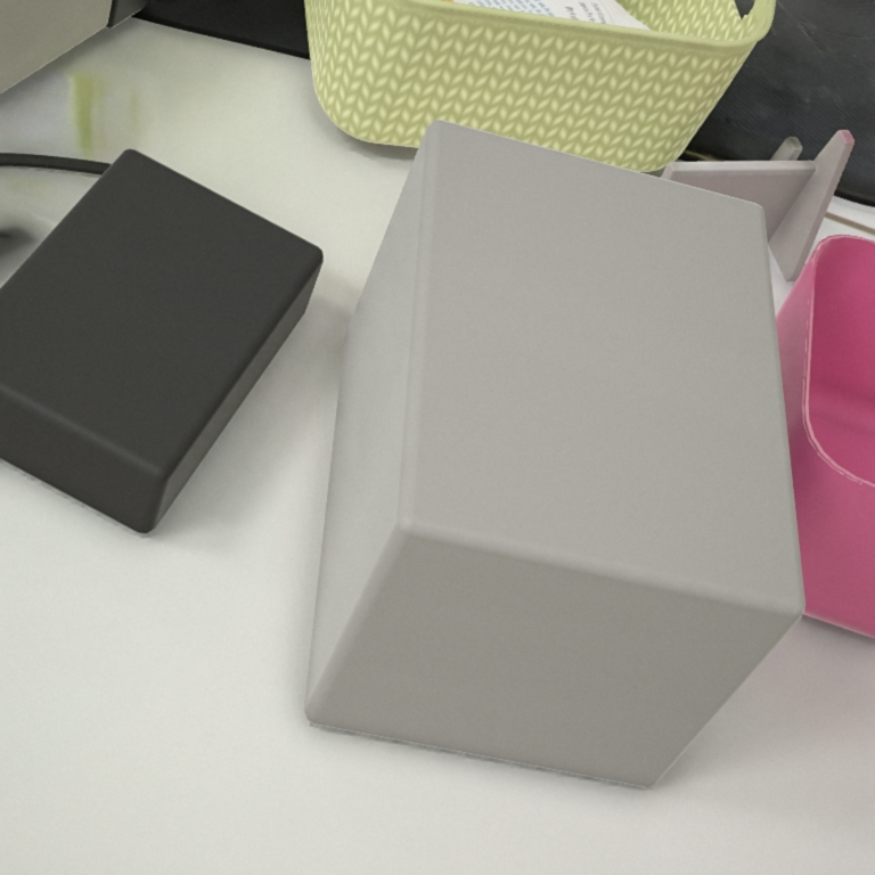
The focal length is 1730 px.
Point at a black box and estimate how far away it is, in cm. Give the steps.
Pixel: (121, 373)
Edge pixels: (25, 259), (238, 407)
Span in pixels = sqrt((238 - 25)^2 + (407 - 259)^2) = 259 px
True span ≈ 8.3 cm
Distance from the camera = focal length * true span / span in pixels = 1730 * 8.3 / 259 = 55.4 cm
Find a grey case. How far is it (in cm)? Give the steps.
Pixel: (514, 296)
Edge pixels: (519, 763), (632, 169)
Span in pixels = sqrt((632 - 519)^2 + (763 - 169)^2) = 605 px
True span ≈ 18.8 cm
Distance from the camera = focal length * true span / span in pixels = 1730 * 18.8 / 605 = 53.8 cm
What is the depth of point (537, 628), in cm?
47.3
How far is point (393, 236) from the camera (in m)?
0.555
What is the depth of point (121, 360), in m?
0.540
